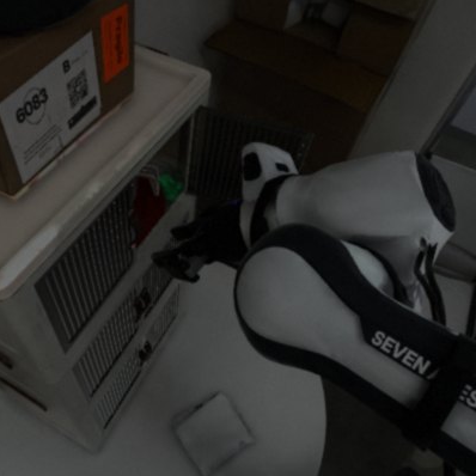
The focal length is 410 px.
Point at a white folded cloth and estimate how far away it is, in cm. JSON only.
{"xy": [223, 434], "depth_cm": 107.8}
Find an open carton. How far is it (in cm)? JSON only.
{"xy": [351, 72], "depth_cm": 116.4}
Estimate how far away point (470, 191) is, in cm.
155.9
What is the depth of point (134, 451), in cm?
105.9
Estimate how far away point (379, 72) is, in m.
1.157
